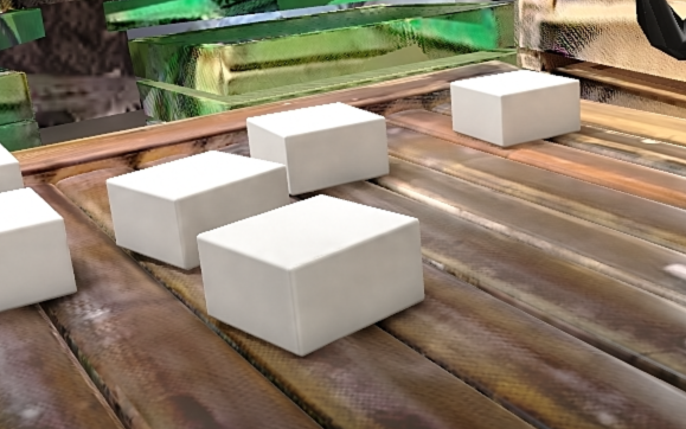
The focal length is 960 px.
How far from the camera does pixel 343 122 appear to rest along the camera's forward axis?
40.9 cm

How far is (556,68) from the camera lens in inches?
24.17

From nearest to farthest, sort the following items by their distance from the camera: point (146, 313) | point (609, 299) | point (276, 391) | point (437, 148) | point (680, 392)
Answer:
point (680, 392), point (276, 391), point (609, 299), point (146, 313), point (437, 148)

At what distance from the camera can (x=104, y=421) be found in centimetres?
23.8

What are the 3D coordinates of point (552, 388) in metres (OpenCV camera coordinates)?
(0.051, 0.042, 0.229)

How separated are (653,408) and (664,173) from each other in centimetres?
19.7

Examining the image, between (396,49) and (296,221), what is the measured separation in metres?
1.025

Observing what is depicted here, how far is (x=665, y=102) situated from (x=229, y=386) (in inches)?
14.46

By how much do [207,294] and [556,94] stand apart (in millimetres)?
235

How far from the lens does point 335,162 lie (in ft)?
1.339

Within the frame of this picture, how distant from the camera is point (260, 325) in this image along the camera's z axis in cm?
26.8

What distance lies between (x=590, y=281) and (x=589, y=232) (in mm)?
45

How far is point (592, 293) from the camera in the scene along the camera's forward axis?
27.7 cm

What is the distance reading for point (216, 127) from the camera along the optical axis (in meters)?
0.506

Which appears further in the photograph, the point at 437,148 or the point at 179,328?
the point at 437,148

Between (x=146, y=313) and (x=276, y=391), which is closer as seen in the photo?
(x=276, y=391)

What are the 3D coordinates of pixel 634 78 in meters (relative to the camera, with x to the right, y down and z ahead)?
(0.179, -0.083, 0.574)

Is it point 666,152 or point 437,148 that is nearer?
point 666,152

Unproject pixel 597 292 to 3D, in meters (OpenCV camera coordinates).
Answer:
(0.075, 0.023, 0.278)

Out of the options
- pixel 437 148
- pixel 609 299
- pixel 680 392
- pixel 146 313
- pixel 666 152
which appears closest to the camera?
pixel 680 392

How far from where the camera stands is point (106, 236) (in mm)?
380

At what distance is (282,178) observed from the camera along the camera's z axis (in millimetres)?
351

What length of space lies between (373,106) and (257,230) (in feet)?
0.883
